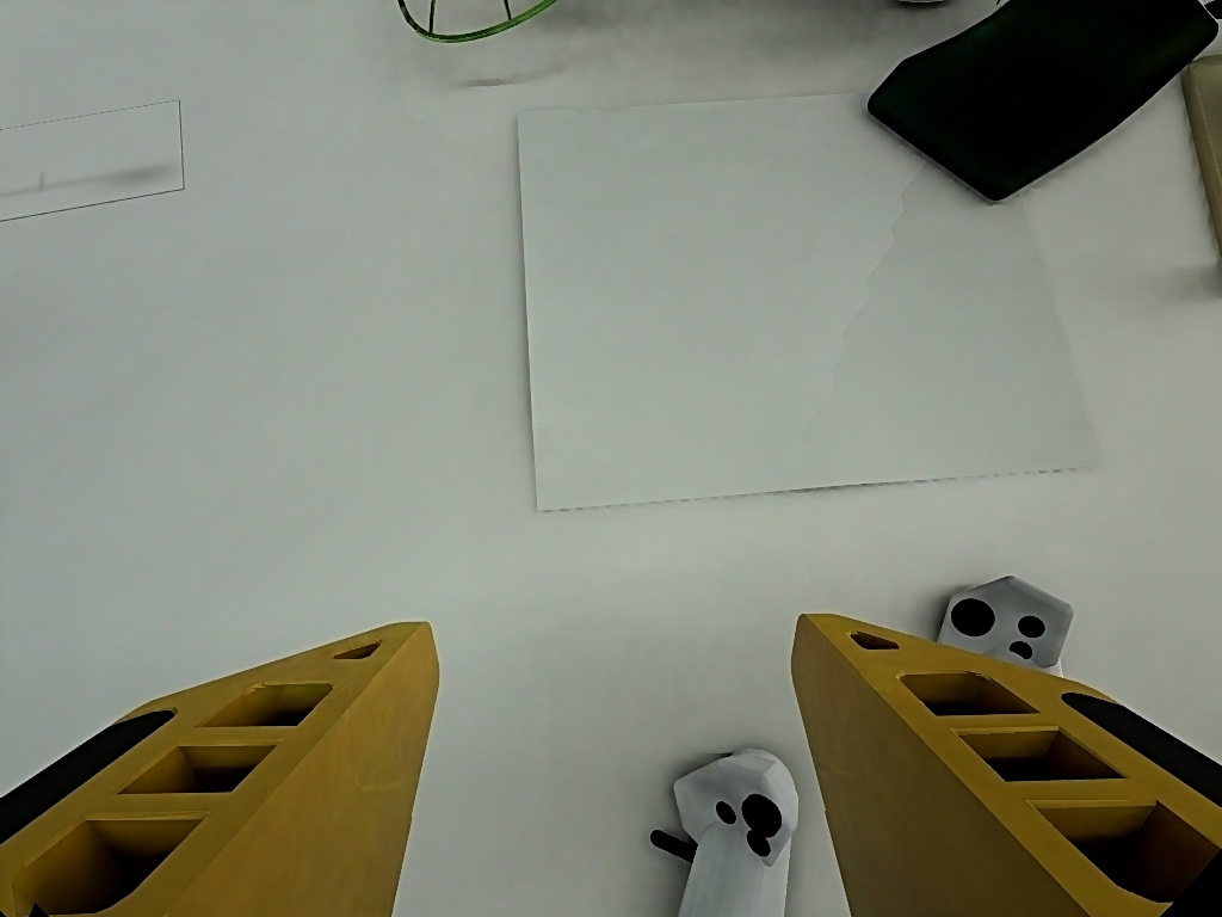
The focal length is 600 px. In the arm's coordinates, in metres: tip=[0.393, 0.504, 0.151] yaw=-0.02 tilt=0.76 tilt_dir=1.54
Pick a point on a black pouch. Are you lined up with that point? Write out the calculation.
Black pouch: at (1075, 61)
Where the gripper would land if it went straight down: (606, 624)
Offset right in the picture ≈ 0.262 m
Offset up in the picture ≈ 0.292 m
Picture right, in the arm's axes = (cos(yaw), sin(yaw)) = (cos(-0.02), sin(-0.02)) = (1.000, -0.020)
Picture up, in the arm's axes = (-sin(yaw), cos(yaw)) = (0.020, 1.000)
Move = offset right * picture right + offset up * picture up = 0.262 * (1.000, -0.020) + 0.292 * (0.020, 1.000) = (0.268, 0.287) m
Goal = tip + move = (0.393, 0.504) + (0.268, 0.287) = (0.661, 0.791) m
Distance to move = sqrt(0.268^2 + 0.287^2) = 0.393 m
Lined up (within 0.02 m)? 0.393 >= 0.02, so no
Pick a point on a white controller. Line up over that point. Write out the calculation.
White controller: at (747, 830)
Where the gripper would land if it went straight down: (606, 624)
Offset right in the picture ≈ 0.055 m
Offset up in the picture ≈ -0.080 m
Picture right, in the arm's axes = (cos(yaw), sin(yaw)) = (cos(-0.02), sin(-0.02)) = (1.000, -0.020)
Picture up, in the arm's axes = (-sin(yaw), cos(yaw)) = (0.020, 1.000)
Move = offset right * picture right + offset up * picture up = 0.055 * (1.000, -0.020) + (-0.080) * (0.020, 1.000) = (0.053, -0.081) m
Goal = tip + move = (0.393, 0.504) + (0.053, -0.081) = (0.446, 0.423) m
Distance to move = sqrt(0.053^2 + (-0.081)^2) = 0.097 m
Lined up before the move (within 0.02 m)? 0.097 >= 0.02, so no
